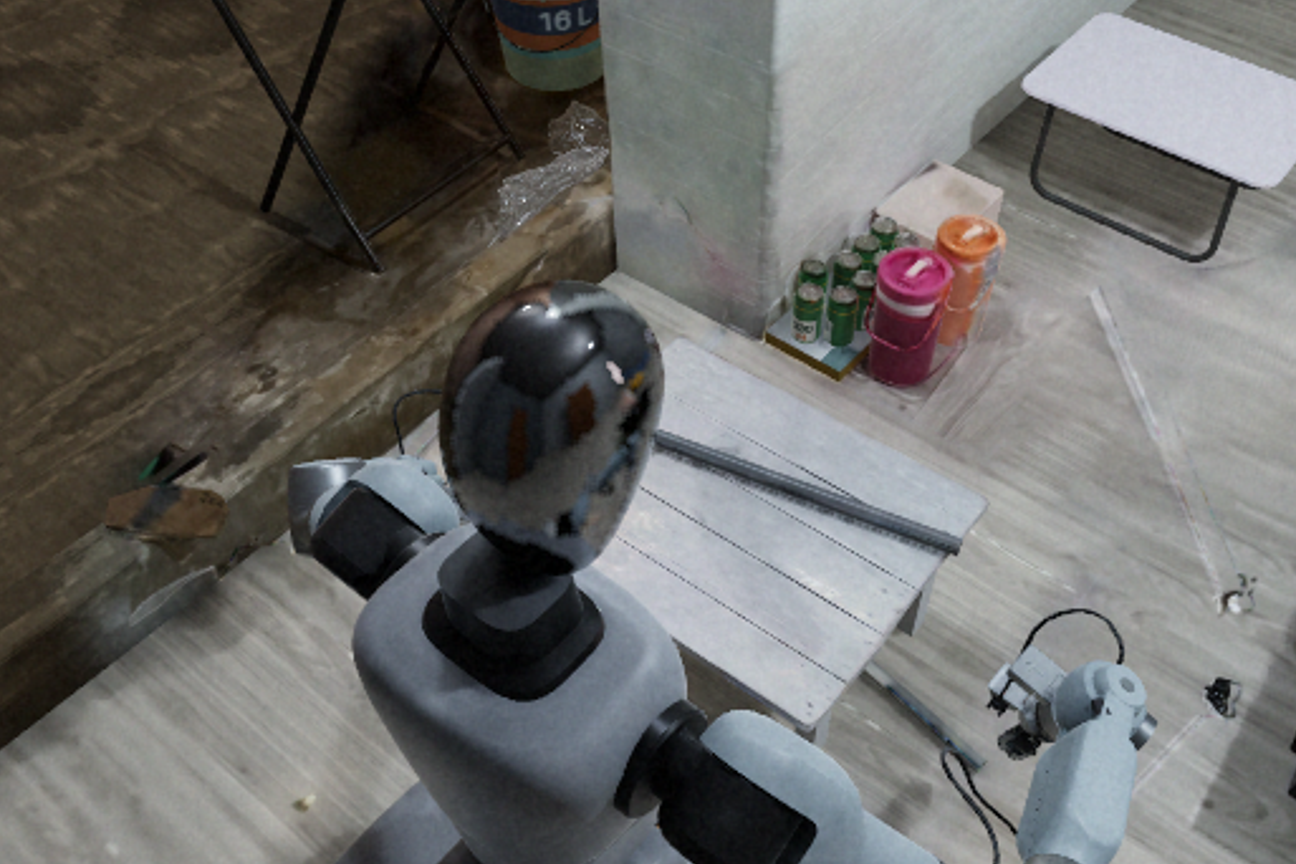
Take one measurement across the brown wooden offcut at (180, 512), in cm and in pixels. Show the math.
Real size ≈ 19.3 cm
Opposite edges: (106, 508), (229, 515)
Size in the image = √((229 − 106)² + (515 − 508)²) = 123 px
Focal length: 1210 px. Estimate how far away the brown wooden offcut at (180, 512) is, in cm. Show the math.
Depth = focal length × real size / size in the image = 1210 × 19.3 / 123 = 189.9 cm
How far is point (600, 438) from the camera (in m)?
0.808
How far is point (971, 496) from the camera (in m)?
1.801
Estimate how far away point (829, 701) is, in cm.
157.6
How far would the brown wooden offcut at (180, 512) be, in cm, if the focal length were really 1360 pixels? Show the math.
Depth = focal length × real size / size in the image = 1360 × 19.3 / 123 = 213.4 cm
